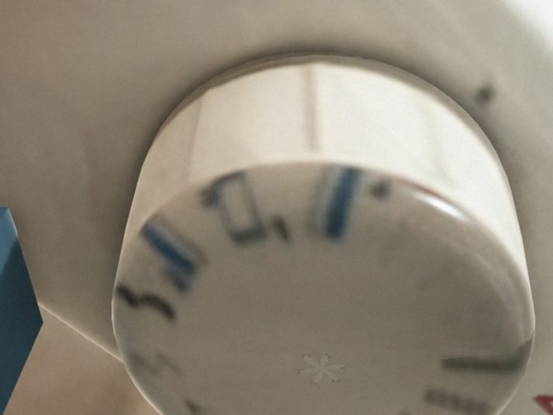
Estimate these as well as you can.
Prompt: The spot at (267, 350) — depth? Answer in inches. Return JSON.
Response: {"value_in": 3}

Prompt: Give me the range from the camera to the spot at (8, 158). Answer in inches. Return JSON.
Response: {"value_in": 3}

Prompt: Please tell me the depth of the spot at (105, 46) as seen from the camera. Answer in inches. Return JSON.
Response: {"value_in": 3}

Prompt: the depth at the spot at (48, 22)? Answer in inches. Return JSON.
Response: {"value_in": 3}

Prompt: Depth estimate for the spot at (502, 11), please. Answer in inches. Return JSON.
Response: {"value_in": 3}

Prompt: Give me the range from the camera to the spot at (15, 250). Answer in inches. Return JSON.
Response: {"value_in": 3}

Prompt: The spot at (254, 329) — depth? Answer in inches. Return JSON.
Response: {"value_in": 3}

